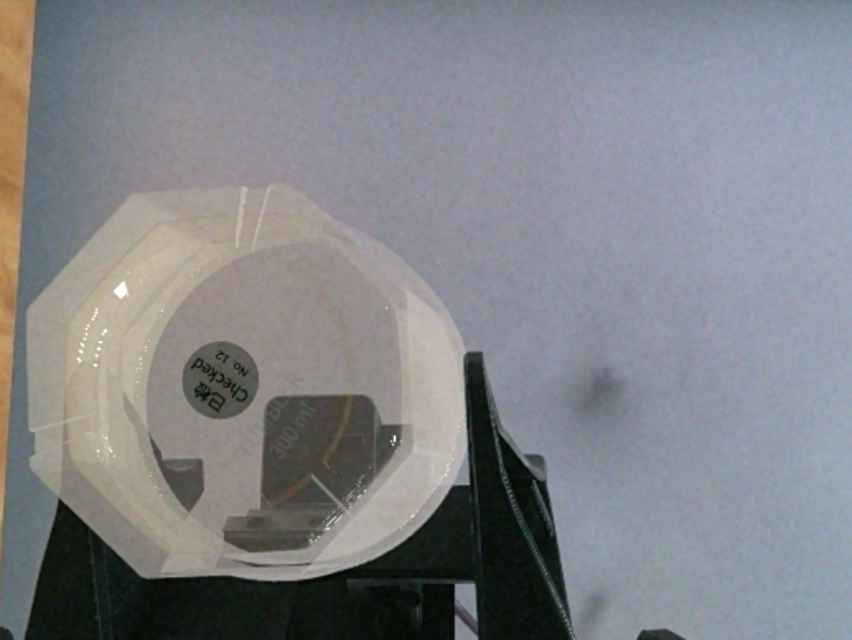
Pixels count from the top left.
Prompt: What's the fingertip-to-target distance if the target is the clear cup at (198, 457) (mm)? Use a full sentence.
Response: Distance from the claw tips to the clear cup at (198, 457) is estimated at 43 mm.

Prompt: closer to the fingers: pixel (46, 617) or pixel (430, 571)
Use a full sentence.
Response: Between pixel (430, 571) and pixel (46, 617), the end-of-arm tool is nearest to pixel (46, 617).

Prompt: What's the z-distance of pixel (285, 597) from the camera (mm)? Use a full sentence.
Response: The picture puts pixel (285, 597) at a depth of 283 mm.

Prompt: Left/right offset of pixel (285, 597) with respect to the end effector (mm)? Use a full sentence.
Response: The lateral move that lines the hand up with pixel (285, 597) is 18 mm left.

